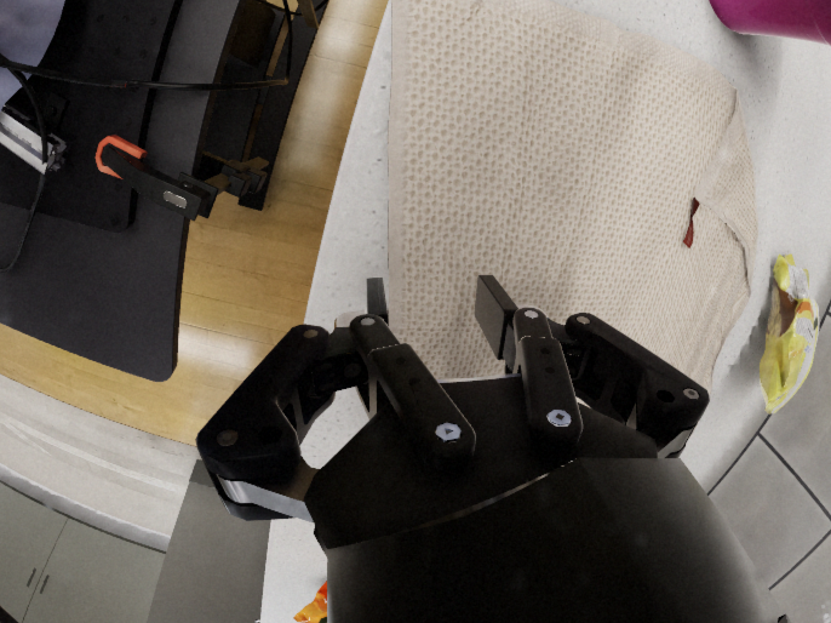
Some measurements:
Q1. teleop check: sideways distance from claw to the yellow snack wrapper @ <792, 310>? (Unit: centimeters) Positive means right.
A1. +34.6

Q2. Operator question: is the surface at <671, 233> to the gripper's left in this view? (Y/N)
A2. N.

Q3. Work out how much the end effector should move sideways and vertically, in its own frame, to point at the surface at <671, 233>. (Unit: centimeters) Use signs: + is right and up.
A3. +17.8, +2.2

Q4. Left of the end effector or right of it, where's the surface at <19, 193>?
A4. left

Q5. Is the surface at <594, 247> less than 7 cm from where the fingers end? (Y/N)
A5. N.

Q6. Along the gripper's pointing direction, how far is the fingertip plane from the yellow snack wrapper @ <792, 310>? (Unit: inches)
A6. 0.2

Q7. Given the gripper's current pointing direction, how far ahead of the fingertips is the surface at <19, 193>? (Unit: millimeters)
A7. 102

